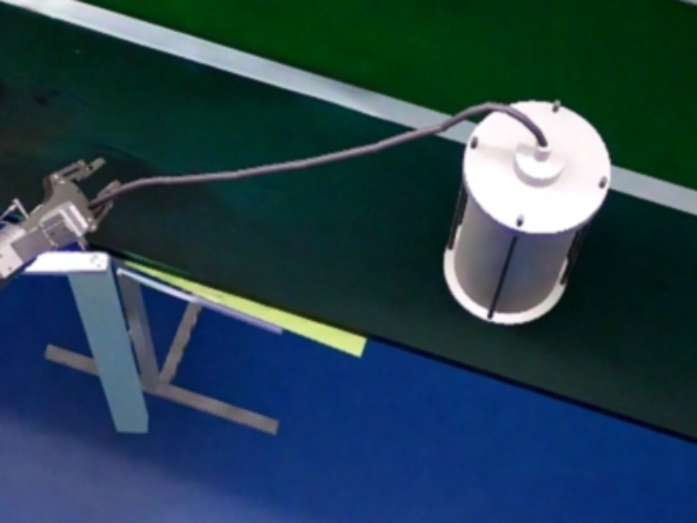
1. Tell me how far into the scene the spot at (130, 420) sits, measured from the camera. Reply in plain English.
Judging by eye, the spot at (130, 420) is 286 centimetres from the camera.
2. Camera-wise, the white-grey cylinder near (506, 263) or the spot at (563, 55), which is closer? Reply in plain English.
Of the white-grey cylinder near (506, 263) and the spot at (563, 55), the shallower in depth is the white-grey cylinder near (506, 263).
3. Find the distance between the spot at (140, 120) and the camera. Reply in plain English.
The range from the camera to the spot at (140, 120) is 233 centimetres.
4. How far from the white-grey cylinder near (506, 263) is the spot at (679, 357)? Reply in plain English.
The direct distance between the spot at (679, 357) and the white-grey cylinder near (506, 263) works out to 33 centimetres.
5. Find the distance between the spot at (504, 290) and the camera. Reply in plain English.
Along the camera's viewing axis, the spot at (504, 290) is 215 centimetres out.
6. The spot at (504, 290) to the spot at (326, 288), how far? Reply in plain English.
distance from the spot at (504, 290) to the spot at (326, 288) is roughly 25 centimetres
